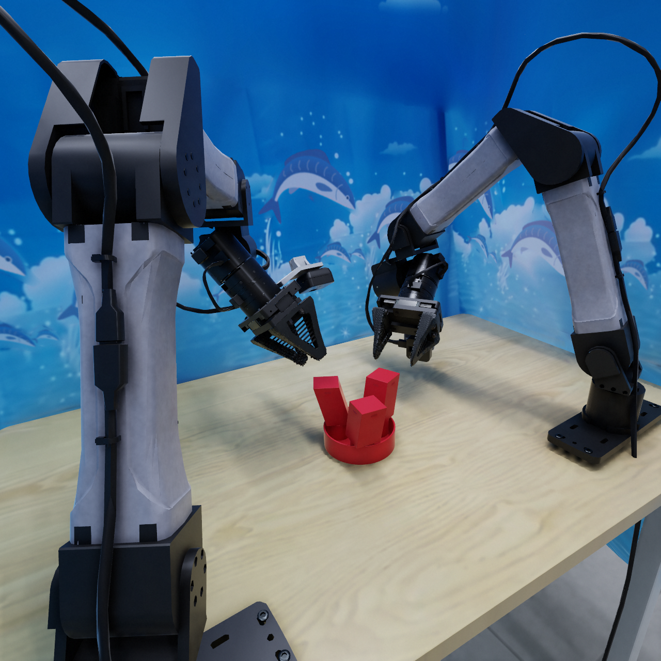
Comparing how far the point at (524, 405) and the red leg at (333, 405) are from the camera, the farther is the point at (524, 405).
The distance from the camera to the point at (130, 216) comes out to 0.28 m.
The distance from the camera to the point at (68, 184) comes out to 0.26 m.
